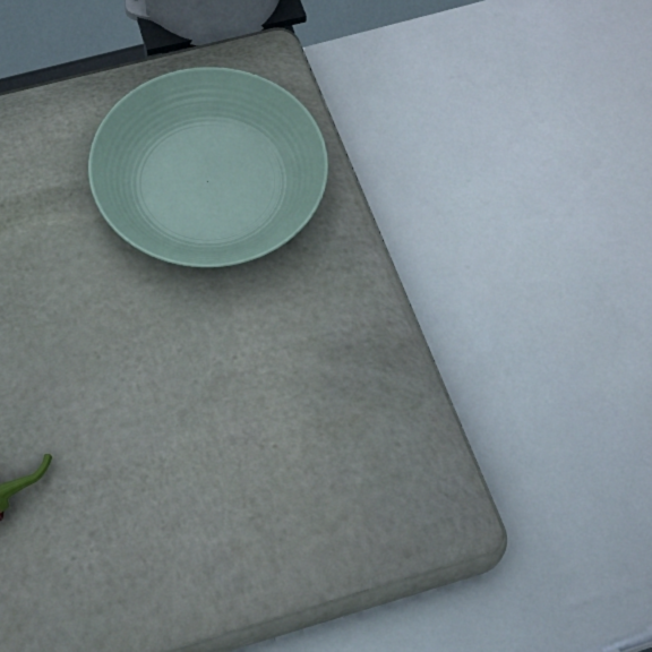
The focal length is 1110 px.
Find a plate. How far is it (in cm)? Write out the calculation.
Pixel: (200, 197)
Edges: (88, 166), (327, 166)
Size in the image = 327 - 88 = 239 px
True size ≈ 19.5 cm
Depth = focal length × true size / size in the image = 1110 × 19.5 / 239 = 90.6 cm
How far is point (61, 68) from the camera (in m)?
1.622
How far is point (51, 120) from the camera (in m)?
0.961
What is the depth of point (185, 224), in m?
0.904
